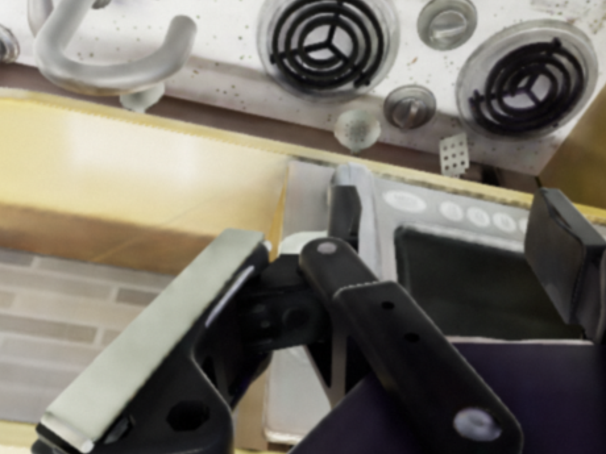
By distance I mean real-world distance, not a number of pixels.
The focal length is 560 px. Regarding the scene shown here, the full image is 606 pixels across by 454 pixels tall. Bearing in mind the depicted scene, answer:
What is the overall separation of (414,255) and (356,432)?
0.228m

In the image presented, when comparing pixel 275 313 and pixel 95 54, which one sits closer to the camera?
pixel 275 313

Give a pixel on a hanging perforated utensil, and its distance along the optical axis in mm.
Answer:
(451,174), 517 mm

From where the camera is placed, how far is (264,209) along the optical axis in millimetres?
353

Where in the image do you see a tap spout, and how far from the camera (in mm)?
[73,76], 347 mm

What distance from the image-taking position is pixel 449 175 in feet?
1.699

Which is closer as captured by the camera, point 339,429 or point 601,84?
point 339,429

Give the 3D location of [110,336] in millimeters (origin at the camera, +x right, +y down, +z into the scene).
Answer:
(-125, 71, 365)

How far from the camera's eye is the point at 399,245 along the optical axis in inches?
11.91

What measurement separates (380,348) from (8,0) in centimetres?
56.0

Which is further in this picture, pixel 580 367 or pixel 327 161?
pixel 327 161

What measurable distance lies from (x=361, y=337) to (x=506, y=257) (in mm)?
249

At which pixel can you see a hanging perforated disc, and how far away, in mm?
[369, 141], 510 mm

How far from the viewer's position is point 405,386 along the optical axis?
0.079 meters

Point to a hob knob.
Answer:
(441, 32)

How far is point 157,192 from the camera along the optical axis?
34.6 cm

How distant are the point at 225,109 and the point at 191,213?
0.849ft

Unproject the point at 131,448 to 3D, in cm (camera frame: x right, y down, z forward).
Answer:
(-2.2, 2.9, 7.3)

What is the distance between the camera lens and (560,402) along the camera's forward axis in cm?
8.3

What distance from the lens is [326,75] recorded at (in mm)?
539

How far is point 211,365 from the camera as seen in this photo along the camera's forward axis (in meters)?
0.102
